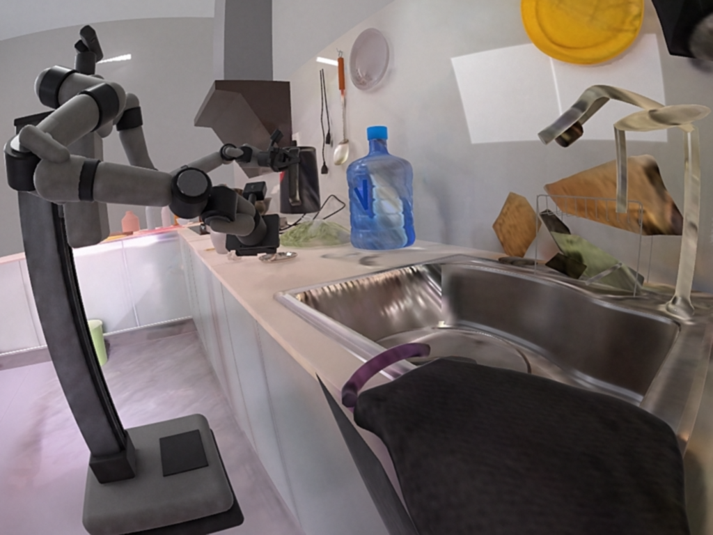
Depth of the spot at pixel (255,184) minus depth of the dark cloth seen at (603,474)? The spot at pixel (255,184) is farther from the camera than the dark cloth seen at (603,474) by 52.7 cm.
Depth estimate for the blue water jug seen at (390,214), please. The distance between the camera and the blue water jug seen at (390,214) comes out to 89.9 cm.
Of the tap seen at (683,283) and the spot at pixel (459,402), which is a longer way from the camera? Of the tap seen at (683,283) and the spot at pixel (459,402), the camera is farther from the tap seen at (683,283).
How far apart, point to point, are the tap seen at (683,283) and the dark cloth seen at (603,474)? Between the tap seen at (683,283) and the dark cloth seen at (603,474), the distance is 39.4 cm.
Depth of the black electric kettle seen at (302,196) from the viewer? The picture puts the black electric kettle seen at (302,196) at a depth of 123.1 cm.
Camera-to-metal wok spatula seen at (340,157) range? The picture puts the metal wok spatula seen at (340,157) at a depth of 131.7 cm.
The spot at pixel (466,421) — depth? In this image, the depth of the spot at pixel (466,421) is roughly 21.3 cm.
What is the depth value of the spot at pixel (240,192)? The camera is separated from the spot at pixel (240,192) by 217.8 cm.
